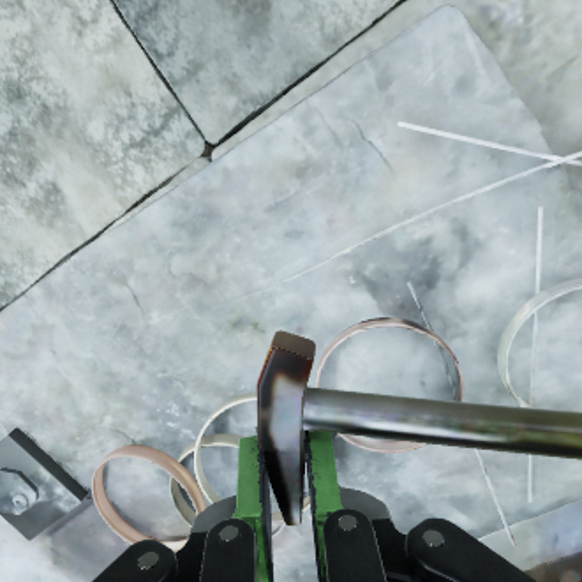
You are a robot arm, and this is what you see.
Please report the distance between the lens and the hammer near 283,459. 5.5 inches
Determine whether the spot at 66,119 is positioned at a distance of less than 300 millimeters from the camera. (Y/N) Y
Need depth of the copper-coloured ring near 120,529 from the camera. 9.2 inches
